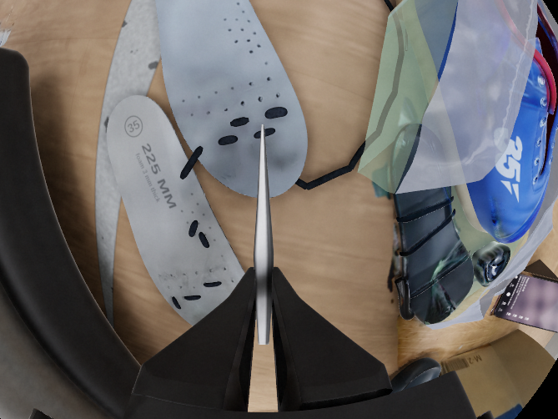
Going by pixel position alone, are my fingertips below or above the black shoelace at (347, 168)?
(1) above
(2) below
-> 2
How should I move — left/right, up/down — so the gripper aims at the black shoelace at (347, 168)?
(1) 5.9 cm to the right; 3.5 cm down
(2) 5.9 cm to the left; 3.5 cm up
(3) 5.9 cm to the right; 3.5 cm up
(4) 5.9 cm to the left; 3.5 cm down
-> 3
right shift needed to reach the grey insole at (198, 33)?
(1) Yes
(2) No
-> 2
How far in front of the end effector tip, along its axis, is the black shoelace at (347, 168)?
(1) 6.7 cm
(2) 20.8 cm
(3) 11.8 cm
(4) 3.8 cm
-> 1
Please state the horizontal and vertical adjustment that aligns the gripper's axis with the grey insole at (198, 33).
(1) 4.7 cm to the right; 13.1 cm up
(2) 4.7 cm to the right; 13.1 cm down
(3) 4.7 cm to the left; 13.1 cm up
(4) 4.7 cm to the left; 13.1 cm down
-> 3
